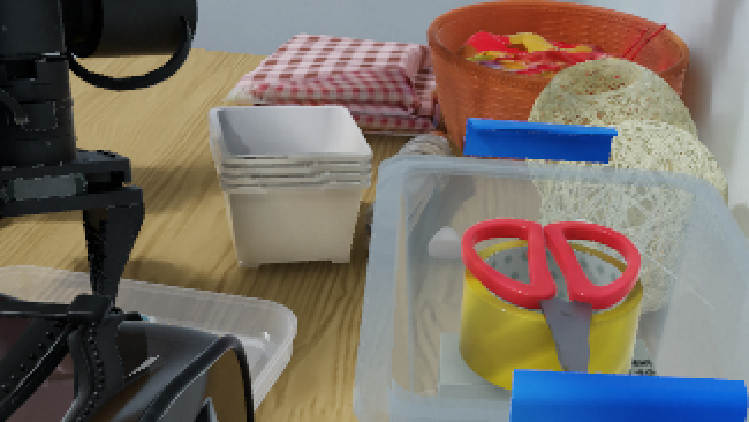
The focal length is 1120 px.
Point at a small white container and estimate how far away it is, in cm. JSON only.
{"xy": [314, 183], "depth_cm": 74.3}
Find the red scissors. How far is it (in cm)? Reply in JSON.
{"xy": [568, 349], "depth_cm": 48.4}
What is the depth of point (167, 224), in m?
0.81
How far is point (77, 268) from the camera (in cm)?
74.2
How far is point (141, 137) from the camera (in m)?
0.96
